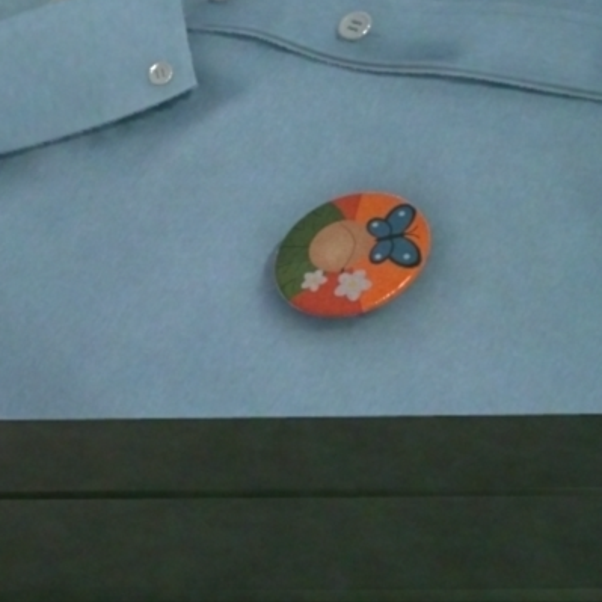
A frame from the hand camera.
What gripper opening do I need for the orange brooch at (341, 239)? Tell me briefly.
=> About 0.04m, judging by the image.
